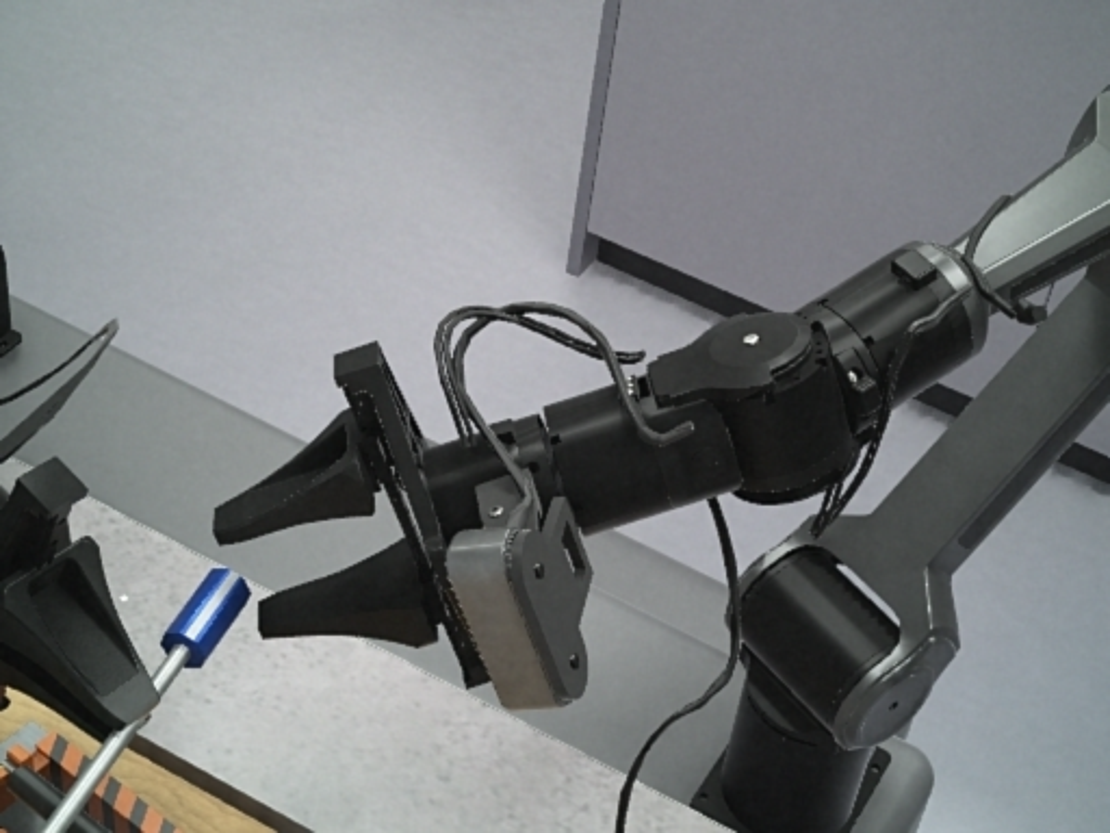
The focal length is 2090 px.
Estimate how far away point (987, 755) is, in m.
2.107
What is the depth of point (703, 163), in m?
2.398
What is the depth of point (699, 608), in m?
1.734
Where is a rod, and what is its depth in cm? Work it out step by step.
Pixel: (191, 638)
Edge pixels: (175, 618), (216, 648)
Apparent size = sqrt((216 - 175)^2 + (648 - 618)^2) = 51 px
Physical size ≈ 2.1 cm
Depth = focal length * physical size / apparent size = 2090 * 2.1 / 51 = 86.1 cm
